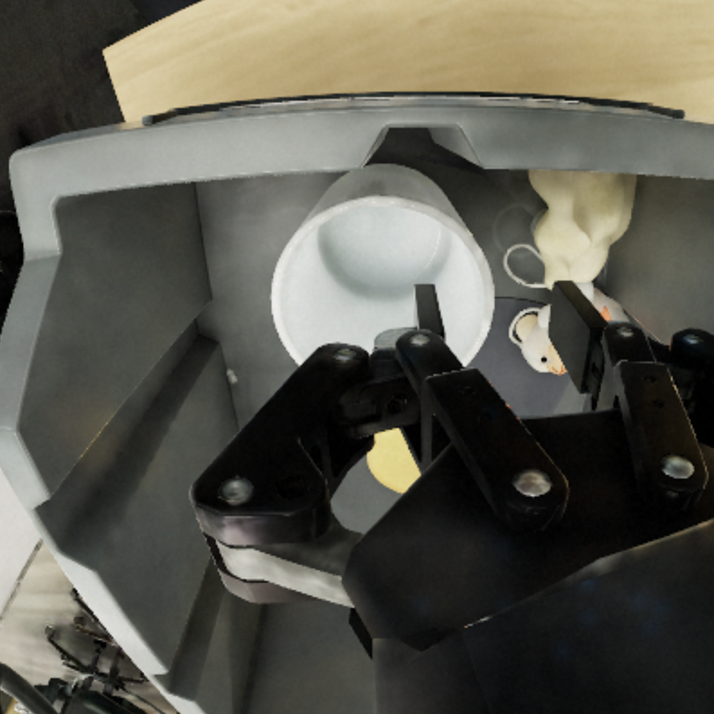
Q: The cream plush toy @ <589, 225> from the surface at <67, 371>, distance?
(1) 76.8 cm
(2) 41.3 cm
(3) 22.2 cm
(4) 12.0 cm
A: 3
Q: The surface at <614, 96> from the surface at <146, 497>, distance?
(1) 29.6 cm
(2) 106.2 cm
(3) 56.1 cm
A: 1
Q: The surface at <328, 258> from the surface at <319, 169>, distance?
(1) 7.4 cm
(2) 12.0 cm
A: 2
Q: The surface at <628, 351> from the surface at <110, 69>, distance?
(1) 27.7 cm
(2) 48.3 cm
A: 1
